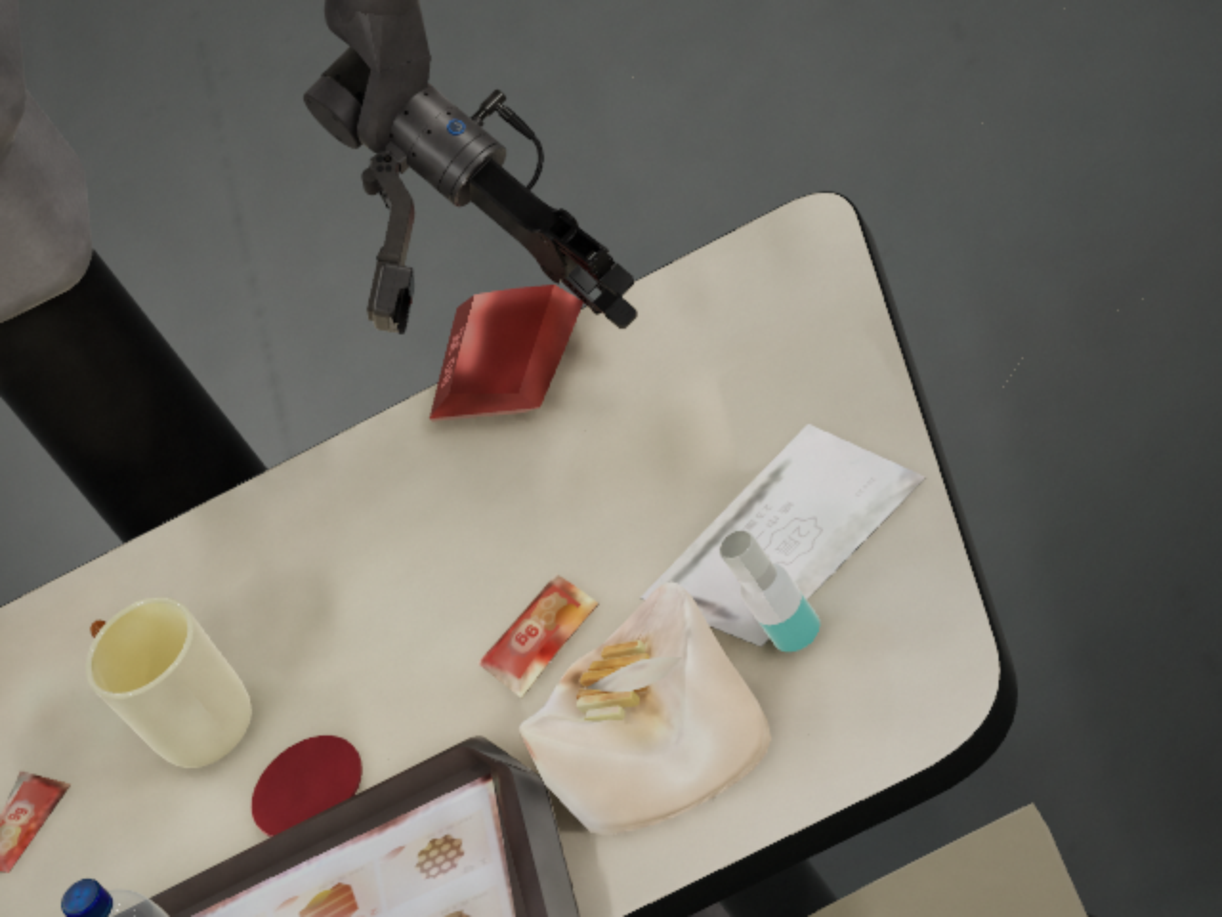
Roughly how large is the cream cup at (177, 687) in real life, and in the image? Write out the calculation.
Actual span ≈ 13.0 cm
Opposite edges: (109, 619), (235, 744)
Span in the image = √((235 − 109)² + (744 − 619)²) = 177 px
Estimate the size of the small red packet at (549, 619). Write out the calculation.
Actual span ≈ 8.9 cm
Opposite edges: (500, 680), (576, 586)
Span in the image = √((576 − 500)² + (680 − 586)²) = 121 px
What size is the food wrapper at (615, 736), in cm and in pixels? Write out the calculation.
Actual span ≈ 15.2 cm
Opposite edges: (544, 782), (731, 663)
Span in the image = √((731 − 544)² + (782 − 663)²) = 222 px
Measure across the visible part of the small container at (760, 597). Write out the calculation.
Actual span ≈ 3.7 cm
Opposite edges: (758, 622), (801, 592)
Span in the image = √((801 − 758)² + (622 − 592)²) = 52 px
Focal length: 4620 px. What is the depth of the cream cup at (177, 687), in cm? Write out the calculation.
Distance = focal length × actual span / span in the image = 4620 × 13.0 / 177 = 339.3 cm
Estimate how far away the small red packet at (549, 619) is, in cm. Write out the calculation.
Distance = focal length × actual span / span in the image = 4620 × 8.9 / 121 = 339.8 cm
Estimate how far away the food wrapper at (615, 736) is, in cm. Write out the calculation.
Distance = focal length × actual span / span in the image = 4620 × 15.2 / 222 = 316.3 cm
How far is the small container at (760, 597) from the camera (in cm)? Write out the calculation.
Distance = focal length × actual span / span in the image = 4620 × 3.7 / 52 = 328.7 cm
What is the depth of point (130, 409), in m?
3.623
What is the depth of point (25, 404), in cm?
360.6
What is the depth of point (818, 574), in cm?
324.0
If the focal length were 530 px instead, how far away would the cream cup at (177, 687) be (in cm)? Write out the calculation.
Distance = focal length × actual span / span in the image = 530 × 13.0 / 177 = 38.9 cm
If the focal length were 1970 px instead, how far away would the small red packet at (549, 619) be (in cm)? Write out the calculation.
Distance = focal length × actual span / span in the image = 1970 × 8.9 / 121 = 144.9 cm
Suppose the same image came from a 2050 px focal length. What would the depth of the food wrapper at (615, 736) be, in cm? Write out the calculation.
Distance = focal length × actual span / span in the image = 2050 × 15.2 / 222 = 140.4 cm
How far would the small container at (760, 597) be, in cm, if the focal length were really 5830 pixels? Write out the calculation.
Distance = focal length × actual span / span in the image = 5830 × 3.7 / 52 = 414.8 cm
